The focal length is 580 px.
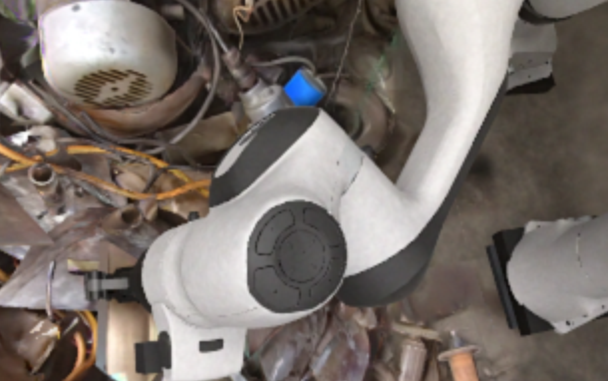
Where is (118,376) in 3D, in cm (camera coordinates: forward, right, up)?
(61.9, -20.1, -20.2)

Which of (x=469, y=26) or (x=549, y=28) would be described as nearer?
(x=469, y=26)

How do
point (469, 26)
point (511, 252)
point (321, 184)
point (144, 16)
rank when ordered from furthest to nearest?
point (511, 252)
point (144, 16)
point (469, 26)
point (321, 184)

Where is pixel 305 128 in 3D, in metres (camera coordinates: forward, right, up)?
(0.417, 0.002, 0.042)

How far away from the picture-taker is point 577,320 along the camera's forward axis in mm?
900

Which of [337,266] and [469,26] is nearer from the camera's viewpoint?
[337,266]

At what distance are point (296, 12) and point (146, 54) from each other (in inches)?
14.20

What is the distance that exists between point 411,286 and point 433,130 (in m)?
0.145

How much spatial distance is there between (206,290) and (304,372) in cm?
41.6

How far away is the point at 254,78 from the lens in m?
0.794

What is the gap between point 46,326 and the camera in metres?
0.609

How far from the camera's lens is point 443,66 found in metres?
0.510

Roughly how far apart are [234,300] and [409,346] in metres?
0.511

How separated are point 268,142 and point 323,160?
41 mm

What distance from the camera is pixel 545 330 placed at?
2.890 ft

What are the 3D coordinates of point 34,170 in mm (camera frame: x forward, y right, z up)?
(610, -274, 18)

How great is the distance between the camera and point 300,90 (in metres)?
0.846

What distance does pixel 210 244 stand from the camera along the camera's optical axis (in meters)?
0.371

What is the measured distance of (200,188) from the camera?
0.778 m

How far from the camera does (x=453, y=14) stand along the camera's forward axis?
486 mm

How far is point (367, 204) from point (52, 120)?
0.492 metres

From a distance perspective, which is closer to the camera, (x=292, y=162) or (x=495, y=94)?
(x=292, y=162)

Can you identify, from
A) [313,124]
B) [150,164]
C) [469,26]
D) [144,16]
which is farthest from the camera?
[150,164]
